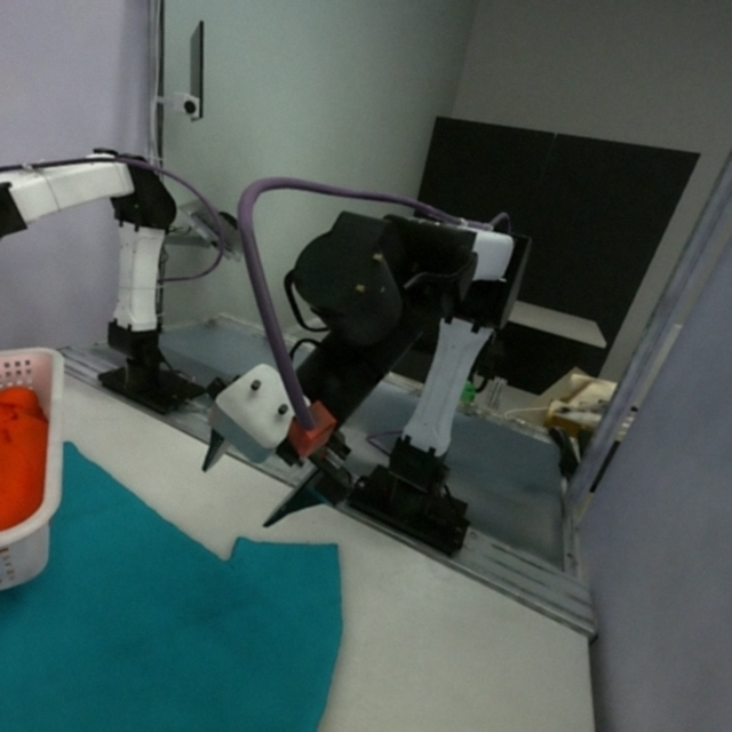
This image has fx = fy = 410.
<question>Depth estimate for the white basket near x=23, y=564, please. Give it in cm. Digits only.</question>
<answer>39.5</answer>
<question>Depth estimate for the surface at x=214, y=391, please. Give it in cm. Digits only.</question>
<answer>26.7</answer>
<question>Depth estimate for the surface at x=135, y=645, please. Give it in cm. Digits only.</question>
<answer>42.7</answer>
